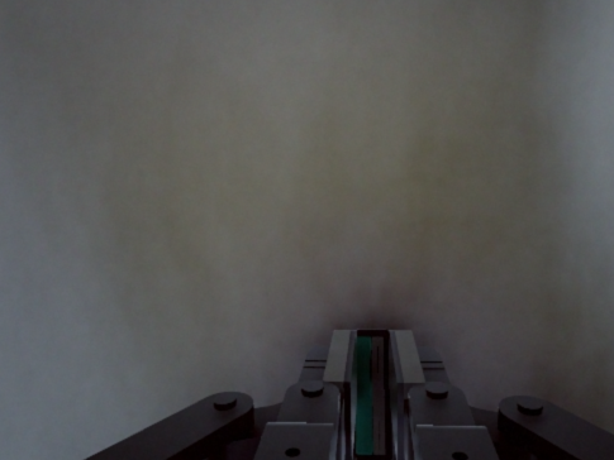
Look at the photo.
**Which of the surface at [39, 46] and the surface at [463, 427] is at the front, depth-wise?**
The surface at [463, 427].

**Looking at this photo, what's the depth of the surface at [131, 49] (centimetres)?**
20.3cm.

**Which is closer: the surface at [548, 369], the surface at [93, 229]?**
The surface at [548, 369].

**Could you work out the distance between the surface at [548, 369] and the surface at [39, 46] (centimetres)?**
22.1cm.

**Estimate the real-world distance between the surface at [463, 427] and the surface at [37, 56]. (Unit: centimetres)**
20.5cm.

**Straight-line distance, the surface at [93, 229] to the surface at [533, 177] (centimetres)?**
15.6cm.

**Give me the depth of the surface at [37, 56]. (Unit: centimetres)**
20.8cm.

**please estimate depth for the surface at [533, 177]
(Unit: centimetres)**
17.4cm.

